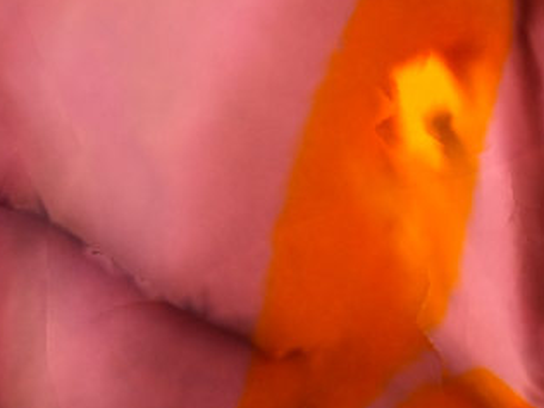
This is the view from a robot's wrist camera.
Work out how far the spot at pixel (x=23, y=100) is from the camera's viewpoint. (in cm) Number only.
9.0
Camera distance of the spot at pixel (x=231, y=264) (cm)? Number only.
9.3
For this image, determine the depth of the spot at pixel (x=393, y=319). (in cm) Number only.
9.6
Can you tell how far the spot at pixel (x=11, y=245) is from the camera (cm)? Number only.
8.0
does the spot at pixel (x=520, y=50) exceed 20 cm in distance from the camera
No
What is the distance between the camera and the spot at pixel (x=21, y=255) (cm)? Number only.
7.9
